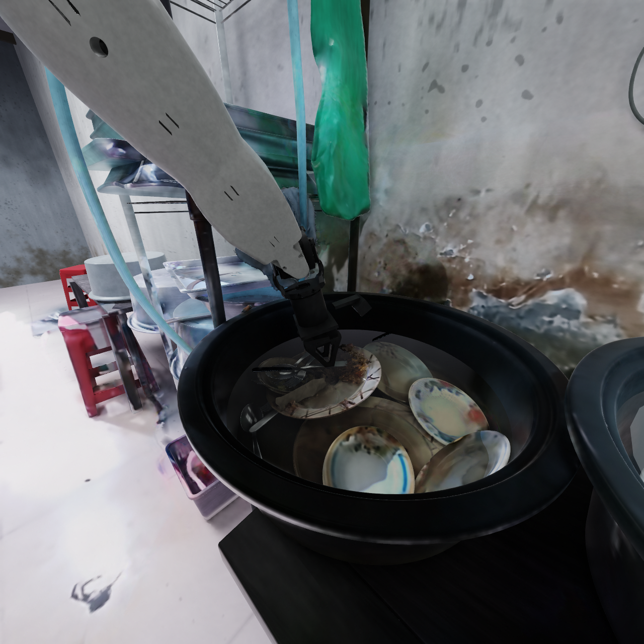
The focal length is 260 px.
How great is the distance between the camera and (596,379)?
0.27 metres

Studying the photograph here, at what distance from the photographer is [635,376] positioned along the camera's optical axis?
302 mm

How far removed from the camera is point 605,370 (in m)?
0.28

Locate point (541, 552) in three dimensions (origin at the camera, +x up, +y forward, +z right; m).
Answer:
(-0.252, 0.285, 0.239)

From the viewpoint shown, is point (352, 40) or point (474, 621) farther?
point (352, 40)

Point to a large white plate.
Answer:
[376,370]

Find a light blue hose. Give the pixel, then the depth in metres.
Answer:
(143, 302), 0.483 metres

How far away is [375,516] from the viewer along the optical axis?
179mm

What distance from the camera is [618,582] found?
0.22 m

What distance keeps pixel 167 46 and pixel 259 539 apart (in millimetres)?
480

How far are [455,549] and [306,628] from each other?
17.2cm

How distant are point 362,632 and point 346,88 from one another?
788 mm

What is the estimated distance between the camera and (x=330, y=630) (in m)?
0.23

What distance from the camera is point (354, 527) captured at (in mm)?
174

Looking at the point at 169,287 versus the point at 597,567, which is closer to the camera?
the point at 597,567

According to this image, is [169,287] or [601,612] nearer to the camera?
[601,612]

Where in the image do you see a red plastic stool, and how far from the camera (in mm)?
(81, 323), 1297 mm

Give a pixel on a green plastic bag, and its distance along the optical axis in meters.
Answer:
[348,195], 0.608 meters

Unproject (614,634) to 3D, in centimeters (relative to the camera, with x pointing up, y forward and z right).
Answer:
(-27.7, 23.0, 25.9)

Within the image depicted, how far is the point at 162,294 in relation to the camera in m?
0.95

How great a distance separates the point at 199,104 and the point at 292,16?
294mm
